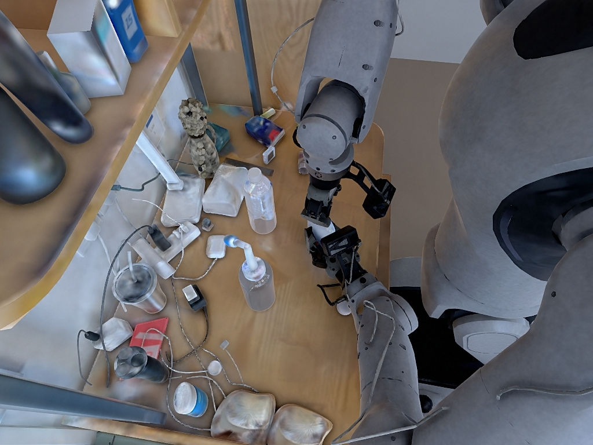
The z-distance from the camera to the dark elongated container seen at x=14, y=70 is 11.2 in.
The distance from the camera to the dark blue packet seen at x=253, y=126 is 41.7 in.
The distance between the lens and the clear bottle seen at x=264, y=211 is 32.0 in.
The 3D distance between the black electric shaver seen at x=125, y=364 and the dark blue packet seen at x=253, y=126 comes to 27.8 in.
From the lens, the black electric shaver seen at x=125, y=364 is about 23.8 in away.
